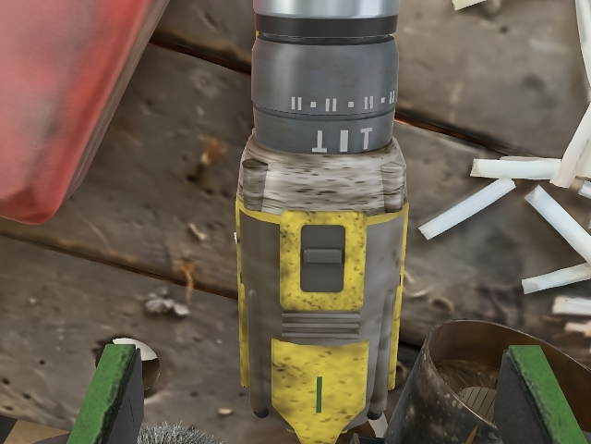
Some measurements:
which one is more distant the yellow cordless drill at (340, 150) or the white strip at (560, 214)
Options: the yellow cordless drill | the white strip
the white strip
How far is the surface at (106, 47) from where the picture was taken?
Options: 12.5 inches | 4.8 inches | 7.7 inches
12.5 inches
Distance of the surface at (534, 376) from the lens?
Options: 17.3 inches | 5.7 inches | 9.9 inches
5.7 inches
Which one is less deep in the scene, the surface at (284, 6) or the surface at (330, 425)?
Options: the surface at (284, 6) | the surface at (330, 425)
the surface at (284, 6)
What depth does the camera see the surface at (277, 100) at?
Options: 1.8 inches | 3.6 inches | 7.2 inches | 14.4 inches
7.2 inches
